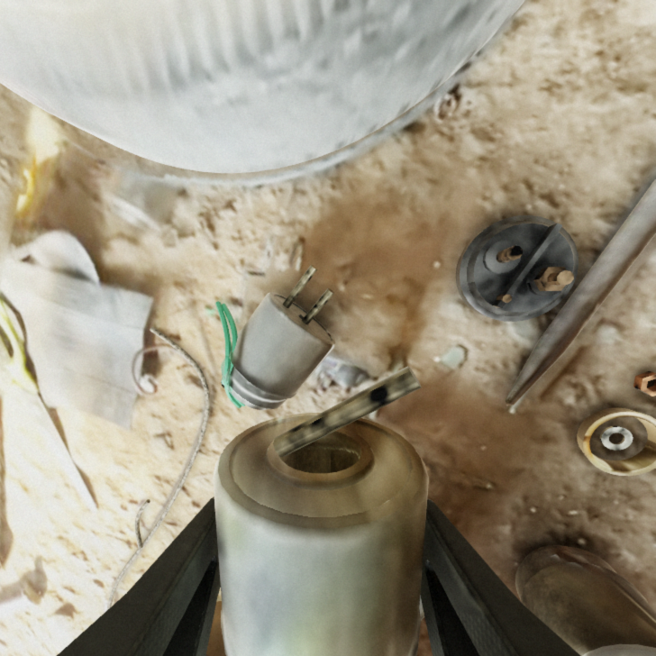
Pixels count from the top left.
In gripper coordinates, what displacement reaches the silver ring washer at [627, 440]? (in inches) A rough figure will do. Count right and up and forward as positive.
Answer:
8, -2, 4
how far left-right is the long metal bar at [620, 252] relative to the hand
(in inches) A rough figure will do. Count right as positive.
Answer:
7
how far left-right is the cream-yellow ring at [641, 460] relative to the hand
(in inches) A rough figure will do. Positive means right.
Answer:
8
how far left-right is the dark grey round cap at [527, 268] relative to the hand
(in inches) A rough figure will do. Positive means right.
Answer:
5
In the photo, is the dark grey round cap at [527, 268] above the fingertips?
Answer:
yes
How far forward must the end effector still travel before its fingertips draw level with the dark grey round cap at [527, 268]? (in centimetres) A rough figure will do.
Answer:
11
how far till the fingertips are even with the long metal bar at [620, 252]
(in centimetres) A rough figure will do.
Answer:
12
